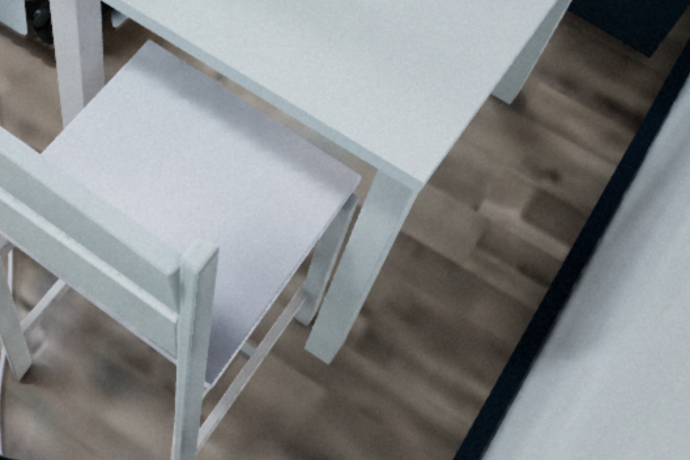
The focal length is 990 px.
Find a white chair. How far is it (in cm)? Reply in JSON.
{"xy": [111, 217], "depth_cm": 89.1}
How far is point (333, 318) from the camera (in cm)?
159.2
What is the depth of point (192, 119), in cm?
142.2
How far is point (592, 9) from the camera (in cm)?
210.5
